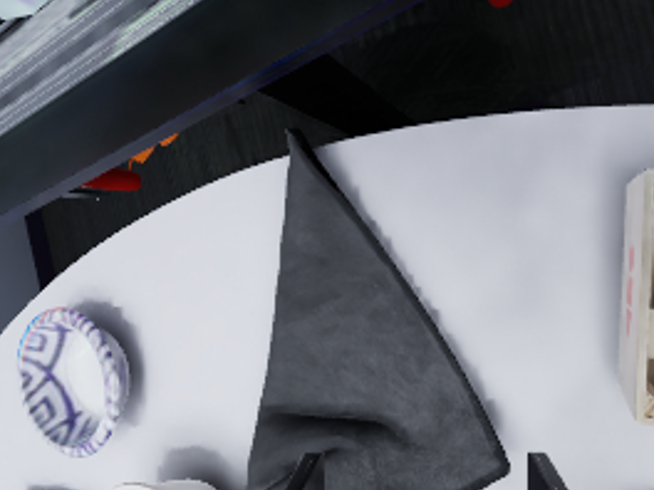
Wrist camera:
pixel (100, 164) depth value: 337 mm.
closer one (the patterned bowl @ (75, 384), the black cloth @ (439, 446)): The black cloth.
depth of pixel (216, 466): 410 mm.
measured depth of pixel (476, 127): 268 mm.
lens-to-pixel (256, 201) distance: 377 mm.
